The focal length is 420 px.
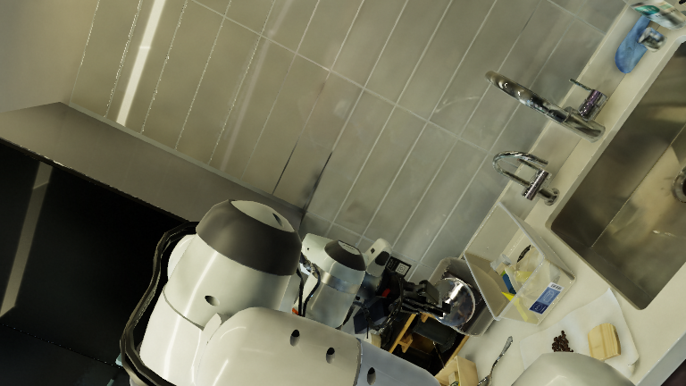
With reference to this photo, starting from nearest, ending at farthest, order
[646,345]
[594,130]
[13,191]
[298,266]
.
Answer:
[298,266] → [646,345] → [13,191] → [594,130]

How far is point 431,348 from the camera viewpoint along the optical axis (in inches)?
55.63

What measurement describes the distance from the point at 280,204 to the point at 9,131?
66.3cm

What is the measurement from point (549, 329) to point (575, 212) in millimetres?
360

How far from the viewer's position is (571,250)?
1031mm

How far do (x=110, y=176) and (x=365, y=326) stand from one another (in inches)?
25.94

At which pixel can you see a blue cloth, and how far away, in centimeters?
(629,46), 109.4 centimeters

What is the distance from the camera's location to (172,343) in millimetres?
367

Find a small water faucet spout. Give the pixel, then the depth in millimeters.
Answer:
(514,178), 1166 millimeters

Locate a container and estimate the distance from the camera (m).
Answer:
(538, 300), 0.984 m

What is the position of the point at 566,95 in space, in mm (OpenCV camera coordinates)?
(617, -270, 1162)

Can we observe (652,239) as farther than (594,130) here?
No

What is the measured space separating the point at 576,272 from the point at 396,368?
32.36 inches

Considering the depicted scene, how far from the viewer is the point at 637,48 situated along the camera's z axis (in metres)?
1.092

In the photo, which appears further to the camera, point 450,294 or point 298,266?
point 450,294

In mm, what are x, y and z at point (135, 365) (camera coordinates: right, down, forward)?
(-137, 114, 279)

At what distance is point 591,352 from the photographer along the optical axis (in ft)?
2.748

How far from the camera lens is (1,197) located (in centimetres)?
91.1

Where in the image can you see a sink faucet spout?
(521, 96)

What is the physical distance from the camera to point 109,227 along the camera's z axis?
934 mm

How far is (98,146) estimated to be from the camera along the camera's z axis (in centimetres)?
105.8
